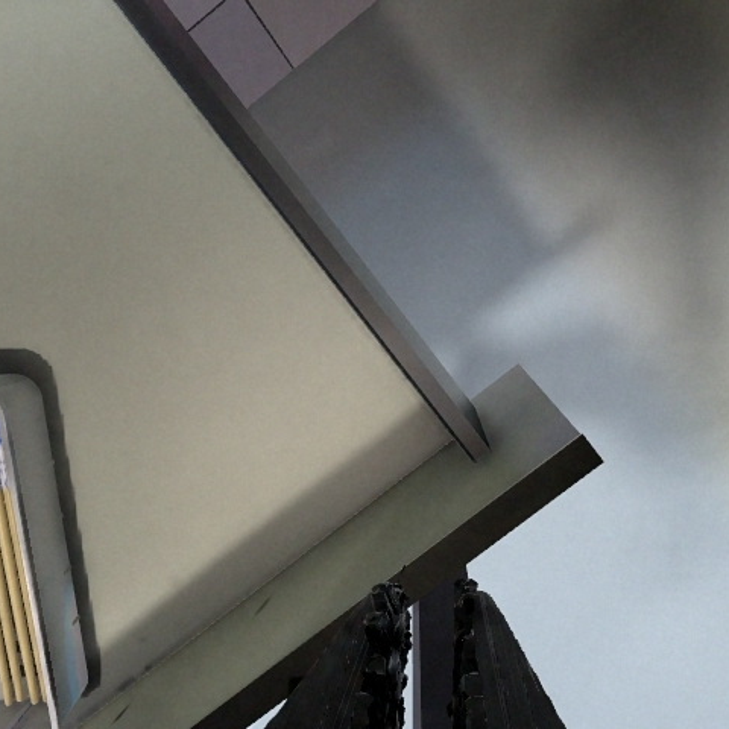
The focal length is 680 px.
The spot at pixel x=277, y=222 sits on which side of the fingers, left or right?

The answer is left.

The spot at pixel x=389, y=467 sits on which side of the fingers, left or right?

The answer is left.

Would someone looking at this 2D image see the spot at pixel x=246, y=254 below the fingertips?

No.

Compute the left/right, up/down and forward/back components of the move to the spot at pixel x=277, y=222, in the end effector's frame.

It's 0.122 m left, 0.037 m down and 0.396 m forward.

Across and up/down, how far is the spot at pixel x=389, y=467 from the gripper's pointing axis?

The in-plane displacement from the gripper axis to the spot at pixel x=389, y=467 amounts to 0.046 m left and 0.208 m down.

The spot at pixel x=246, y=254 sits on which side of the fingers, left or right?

The answer is left.

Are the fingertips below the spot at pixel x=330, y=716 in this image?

No.

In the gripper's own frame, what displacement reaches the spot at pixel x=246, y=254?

Measured from the fingertips in gripper coordinates, the spot at pixel x=246, y=254 lies 0.144 m left, 0.057 m down and 0.388 m forward.

